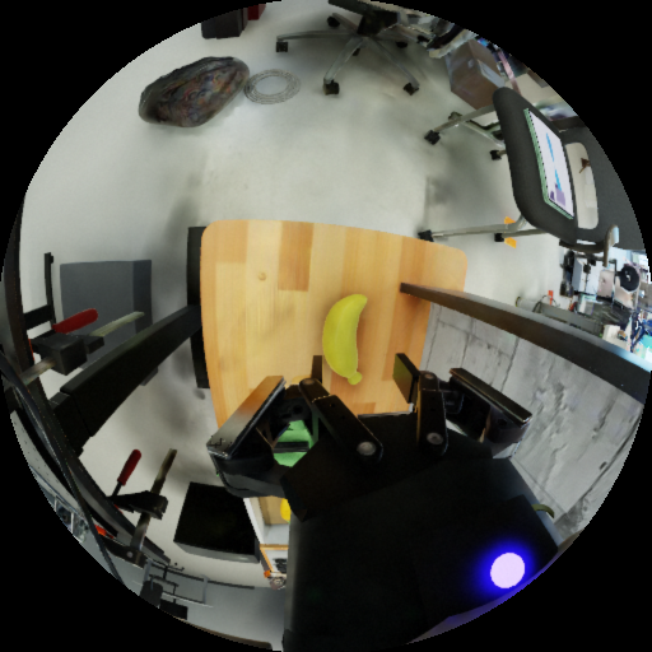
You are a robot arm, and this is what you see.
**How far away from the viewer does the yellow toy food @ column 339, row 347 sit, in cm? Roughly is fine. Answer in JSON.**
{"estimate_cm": 20}

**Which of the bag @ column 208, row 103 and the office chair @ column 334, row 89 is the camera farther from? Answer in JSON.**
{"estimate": "office chair"}

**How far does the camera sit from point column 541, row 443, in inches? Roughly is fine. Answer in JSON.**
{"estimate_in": 4}

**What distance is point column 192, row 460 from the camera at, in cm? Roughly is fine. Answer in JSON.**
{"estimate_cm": 93}

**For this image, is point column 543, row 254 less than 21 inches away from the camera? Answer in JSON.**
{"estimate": false}

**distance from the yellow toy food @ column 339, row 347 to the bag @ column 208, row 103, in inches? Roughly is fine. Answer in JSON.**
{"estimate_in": 35}

